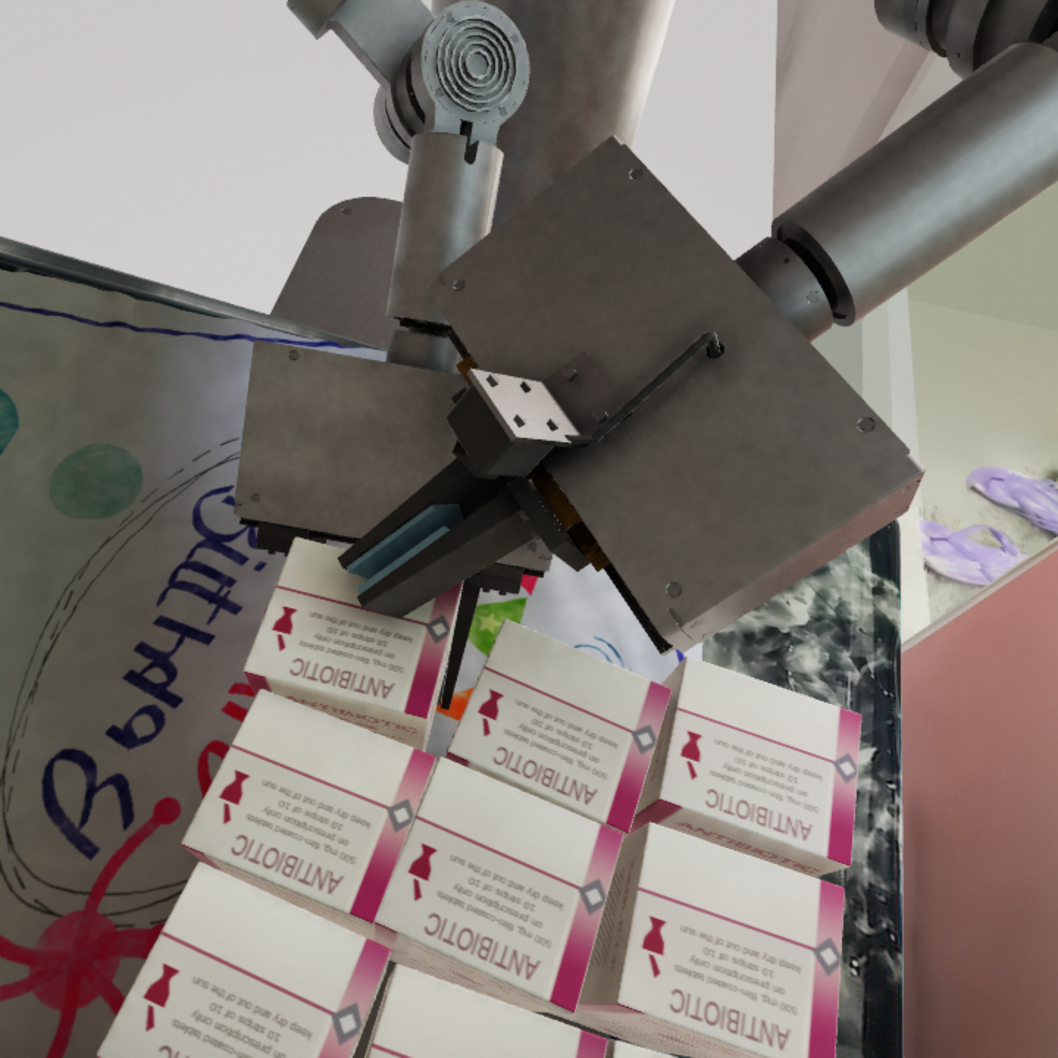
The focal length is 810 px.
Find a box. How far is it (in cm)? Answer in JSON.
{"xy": [522, 882], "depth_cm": 26.8}
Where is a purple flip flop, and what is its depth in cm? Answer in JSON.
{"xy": [1011, 497], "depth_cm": 132.5}
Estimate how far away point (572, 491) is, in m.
0.251
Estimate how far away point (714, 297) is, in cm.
24.8
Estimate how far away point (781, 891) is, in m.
0.273
